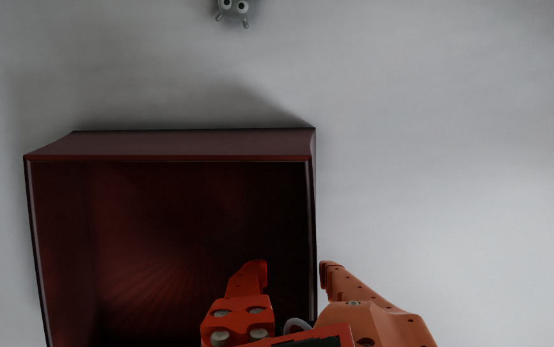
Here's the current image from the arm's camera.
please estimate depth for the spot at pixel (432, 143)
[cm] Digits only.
22.0
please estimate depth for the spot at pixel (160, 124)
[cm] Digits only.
22.1
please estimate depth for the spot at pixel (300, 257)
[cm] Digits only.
23.5
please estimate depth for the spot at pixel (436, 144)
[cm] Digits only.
22.0
